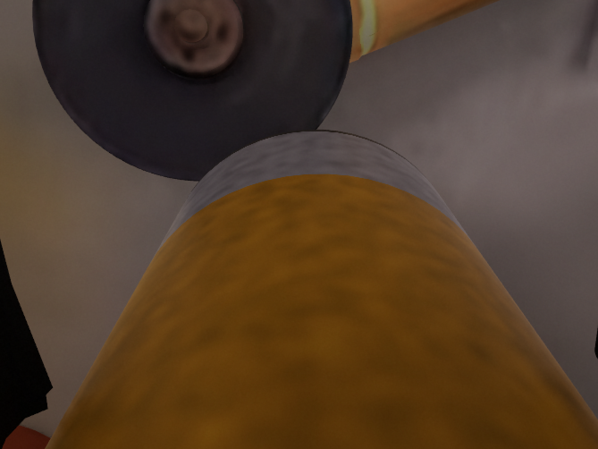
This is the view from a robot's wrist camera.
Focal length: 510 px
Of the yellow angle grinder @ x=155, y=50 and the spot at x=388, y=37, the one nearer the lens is the yellow angle grinder @ x=155, y=50.
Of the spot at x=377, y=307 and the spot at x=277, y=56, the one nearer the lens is the spot at x=377, y=307.
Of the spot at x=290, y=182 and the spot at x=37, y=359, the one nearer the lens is the spot at x=37, y=359.
